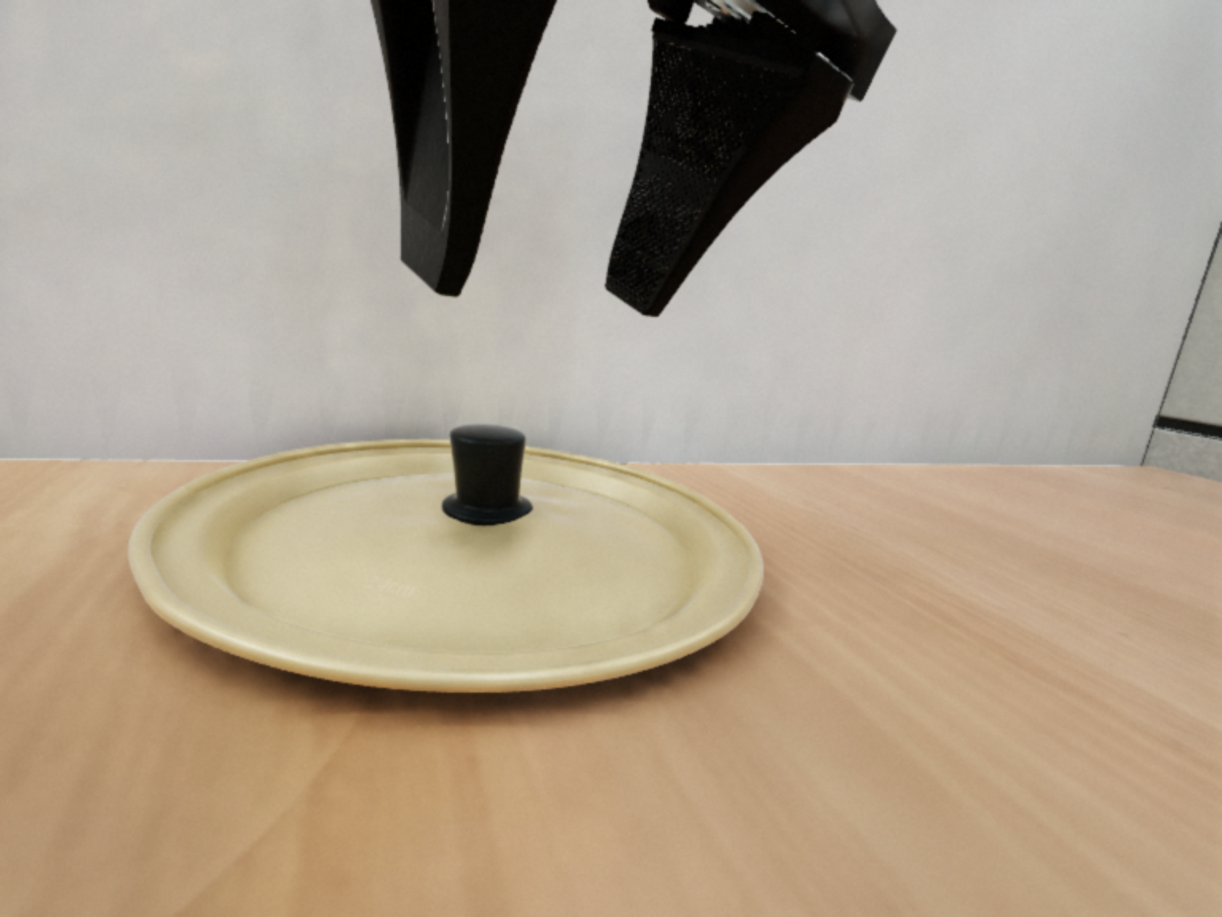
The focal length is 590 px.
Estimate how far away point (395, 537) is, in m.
0.154
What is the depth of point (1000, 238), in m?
0.357
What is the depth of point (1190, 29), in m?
0.370
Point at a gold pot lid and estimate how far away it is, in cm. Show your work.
Location: (282, 567)
Edge pixels: (129, 558), (762, 558)
Apparent size = 762 - 129 = 633 px
Real size ≈ 15.6 cm
Distance = focal length × real size / apparent size = 590 × 15.6 / 633 = 14.5 cm
